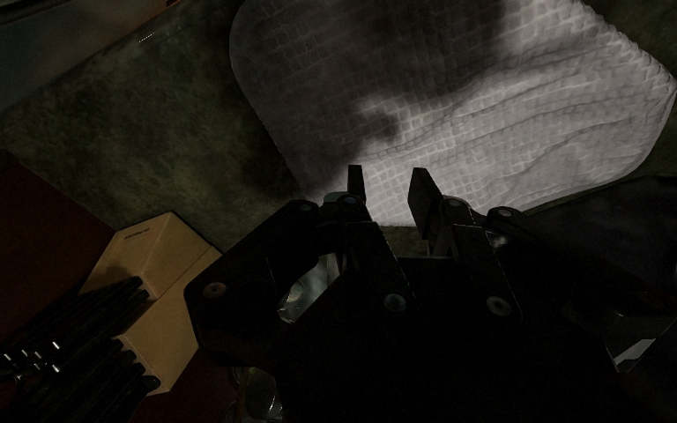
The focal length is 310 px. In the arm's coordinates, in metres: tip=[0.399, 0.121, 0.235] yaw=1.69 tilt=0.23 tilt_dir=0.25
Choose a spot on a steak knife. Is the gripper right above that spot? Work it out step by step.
Steak knife: pixel (60, 342)
Going straight down, the gripper lands at: (357, 58)
Error right in the picture ~ -0.268 m
Error up in the picture ~ -0.186 m
Picture right, in the arm's axes = (cos(yaw), sin(yaw)) = (cos(1.69), sin(1.69)) = (-0.119, 0.993)
Picture up, in the arm's axes = (-sin(yaw), cos(yaw)) = (-0.993, -0.119)
Move = error right * picture right + error up * picture up = -0.268 * (-0.119, 0.993) + (-0.186) * (-0.993, -0.119) = (0.217, -0.244) m
Goal = tip + move = (0.399, 0.121) + (0.217, -0.244) = (0.616, -0.123) m
Distance to move = sqrt(0.217**2 + (-0.244)**2) = 0.327 m
Lined up (within 0.02 m)? 0.327 >= 0.02, so no
